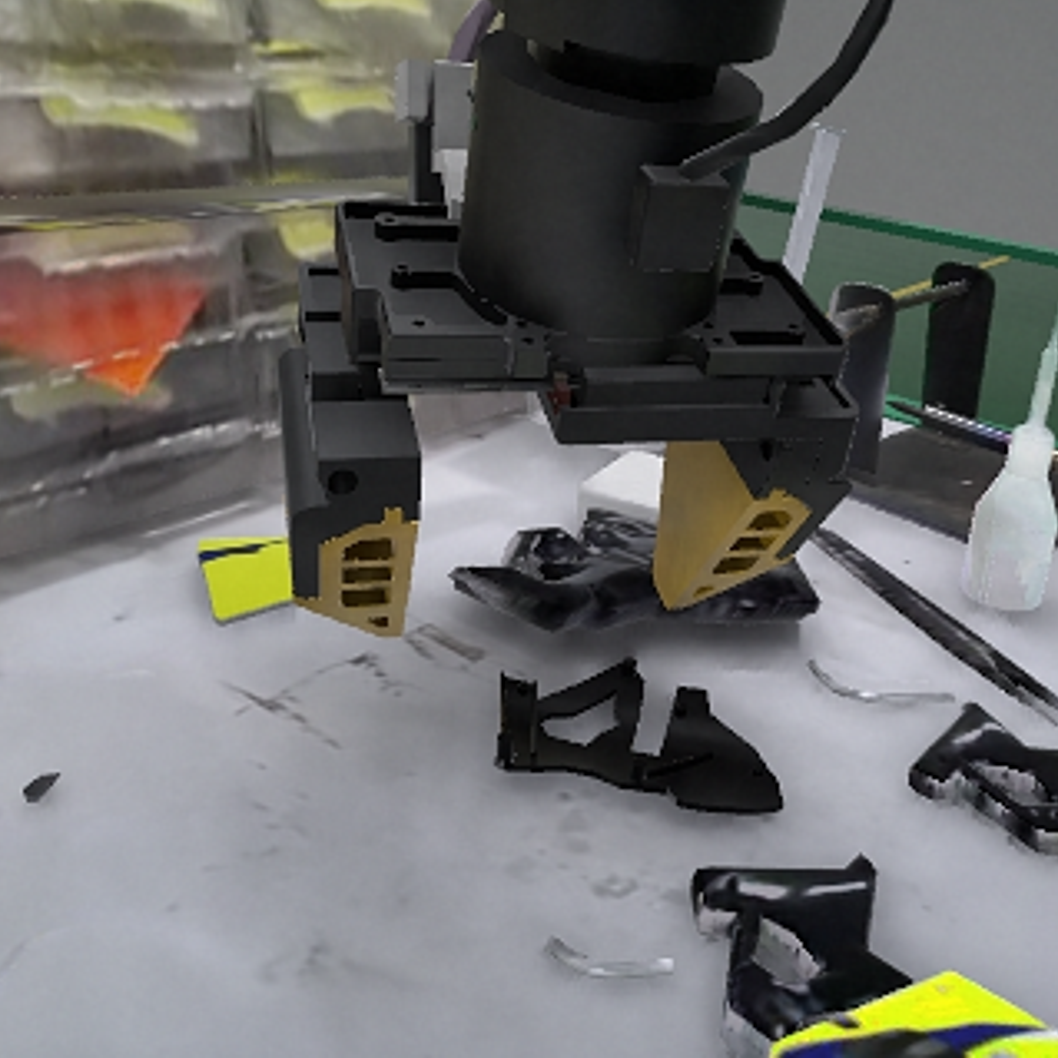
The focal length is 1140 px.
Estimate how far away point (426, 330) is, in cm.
21.5
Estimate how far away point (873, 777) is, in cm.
29.2
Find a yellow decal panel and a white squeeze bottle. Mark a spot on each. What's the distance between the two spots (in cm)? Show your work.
Yellow decal panel: pixel (240, 592), depth ~ 33.7 cm
White squeeze bottle: pixel (1009, 502), depth ~ 37.9 cm
Difference in the image plane ~ 24.2 cm
Depth difference = 37.9 - 33.7 = 4.2 cm
Distance = sqrt(difference in the image plane**2 + depth difference**2) = sqrt(24.2**2 + 4.2**2) = 24.6 cm
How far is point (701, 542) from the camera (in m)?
0.290
